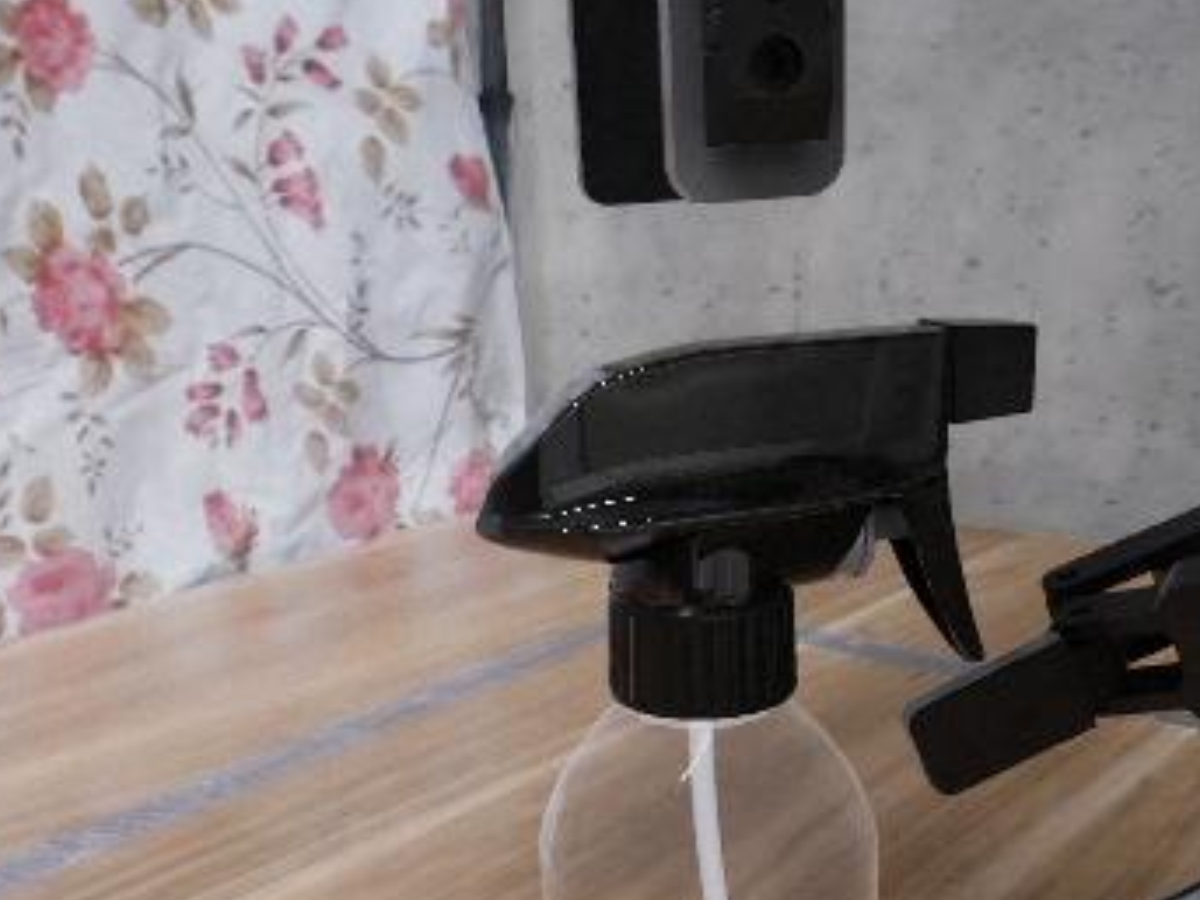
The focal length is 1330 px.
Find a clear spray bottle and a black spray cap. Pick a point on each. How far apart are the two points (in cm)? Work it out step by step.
Clear spray bottle: pixel (760, 894), depth ≈ 20.9 cm
Black spray cap: pixel (799, 457), depth ≈ 20.9 cm
Difference across the image ≈ 6.9 cm
Depth difference = 20.9 − 20.9 = 0.0 cm
Total distance = √(difference across the image² + depth difference²) = √(6.9² + 0.0²) = 6.9 cm
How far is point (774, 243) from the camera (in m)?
0.857
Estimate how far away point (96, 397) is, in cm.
73.2
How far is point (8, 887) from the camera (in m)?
0.439
